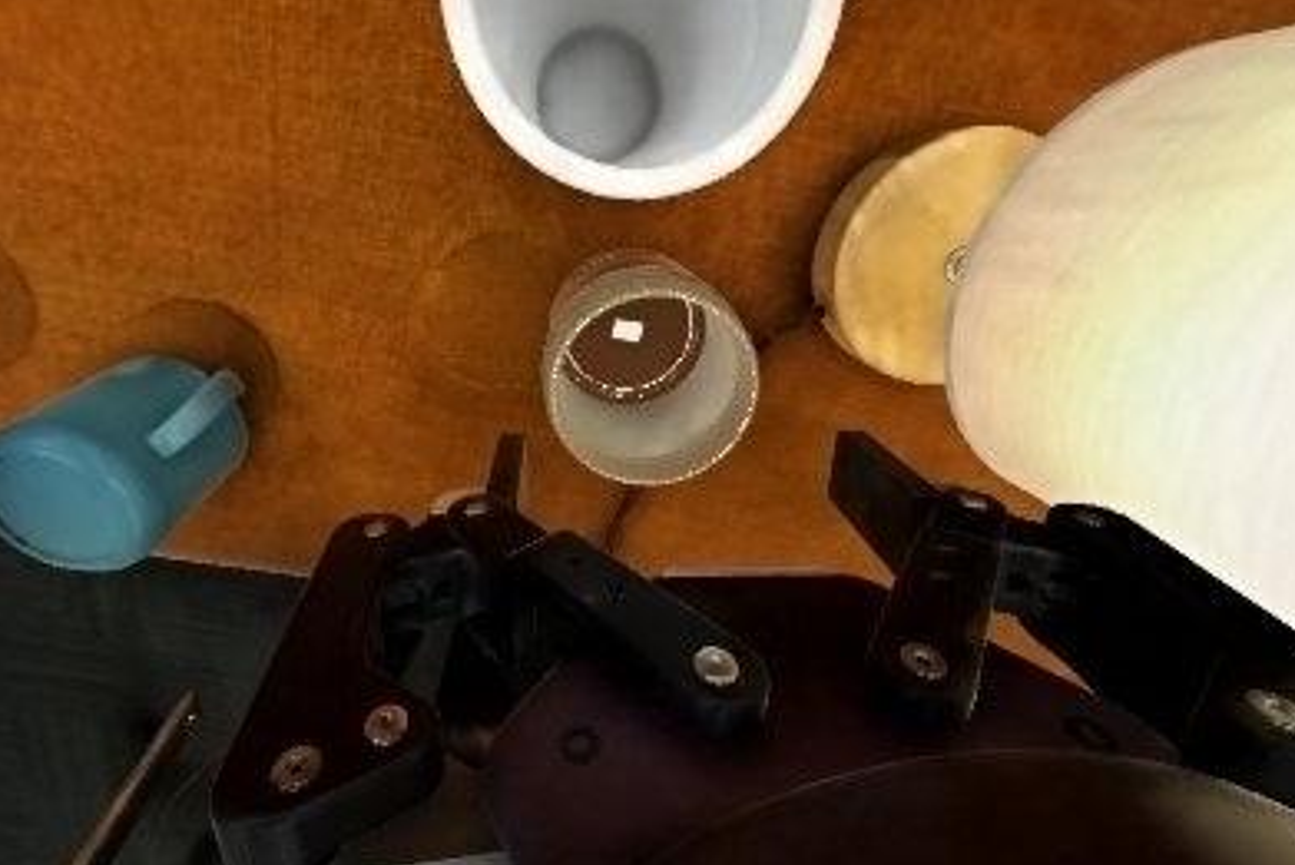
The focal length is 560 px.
Q: how far between the cylindrical container at pixel (664, 333) and the blue mug at pixel (104, 462)
Use a full sentence.
A: The distance from the cylindrical container at pixel (664, 333) to the blue mug at pixel (104, 462) is 26.7 centimetres.
Q: Work out how far the blue mug is from the camera's viewpoint. Use a full sentence.
A: From the viewpoint of this photo, the blue mug is 24.3 centimetres away.
Q: open gripper how much for the cylindrical container at pixel (664, 333)? Use a full sentence.
A: The width of the cylindrical container at pixel (664, 333) is 7.9 centimetres.
